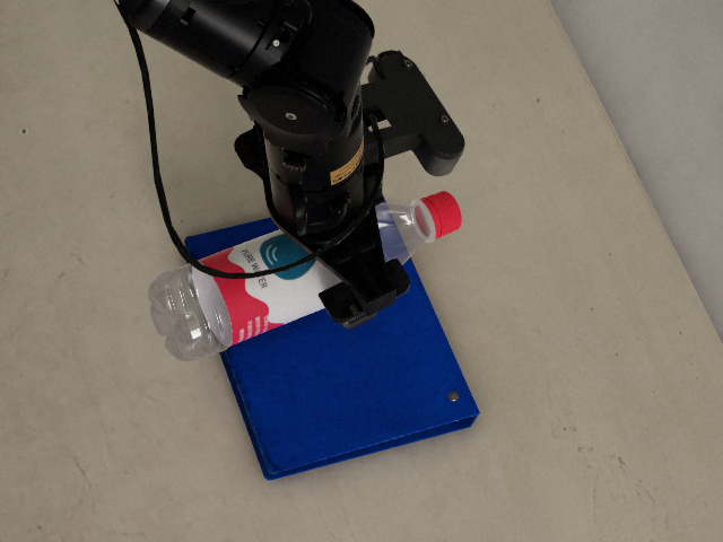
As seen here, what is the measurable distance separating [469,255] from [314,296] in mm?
164

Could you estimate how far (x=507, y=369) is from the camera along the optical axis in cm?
104.3

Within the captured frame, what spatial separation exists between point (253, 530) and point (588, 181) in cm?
40.2

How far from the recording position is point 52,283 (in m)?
1.008

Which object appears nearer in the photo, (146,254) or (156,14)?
(156,14)

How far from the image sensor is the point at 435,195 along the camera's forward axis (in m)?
1.030

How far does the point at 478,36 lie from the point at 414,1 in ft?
0.202

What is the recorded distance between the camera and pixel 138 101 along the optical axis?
43.57 inches

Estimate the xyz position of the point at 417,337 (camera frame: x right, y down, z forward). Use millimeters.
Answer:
(39, 46, 1018)

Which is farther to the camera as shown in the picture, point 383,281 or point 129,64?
point 129,64

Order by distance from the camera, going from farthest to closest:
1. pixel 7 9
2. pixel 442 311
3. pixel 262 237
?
pixel 7 9 → pixel 442 311 → pixel 262 237

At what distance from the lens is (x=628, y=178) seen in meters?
1.161

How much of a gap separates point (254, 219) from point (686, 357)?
1.093 ft

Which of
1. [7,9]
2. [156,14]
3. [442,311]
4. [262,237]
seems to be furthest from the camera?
[7,9]

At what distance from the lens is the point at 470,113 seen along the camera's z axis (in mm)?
1165

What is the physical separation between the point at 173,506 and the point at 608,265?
0.385 meters

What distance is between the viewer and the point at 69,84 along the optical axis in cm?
110.2

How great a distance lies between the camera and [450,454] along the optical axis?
998mm

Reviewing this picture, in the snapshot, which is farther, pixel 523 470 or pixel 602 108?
pixel 602 108

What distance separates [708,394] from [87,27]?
54.7cm

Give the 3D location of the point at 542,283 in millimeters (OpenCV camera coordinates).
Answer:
(135, 10, 1090)

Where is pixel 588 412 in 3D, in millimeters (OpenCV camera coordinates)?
(160, 100, 1037)

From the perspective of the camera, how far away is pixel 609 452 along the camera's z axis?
1023 millimetres
